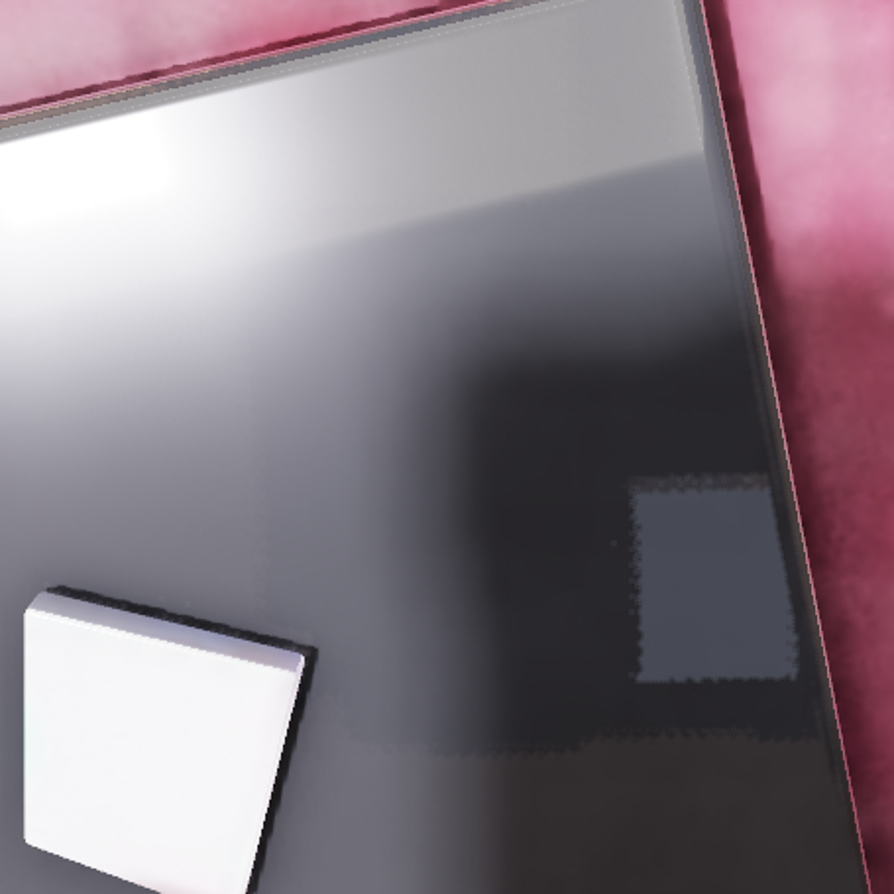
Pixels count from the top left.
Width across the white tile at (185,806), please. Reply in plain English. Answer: Somewhere near 1.7 centimeters.
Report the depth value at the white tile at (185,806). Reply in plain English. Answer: I'd estimate 15.1 centimeters.
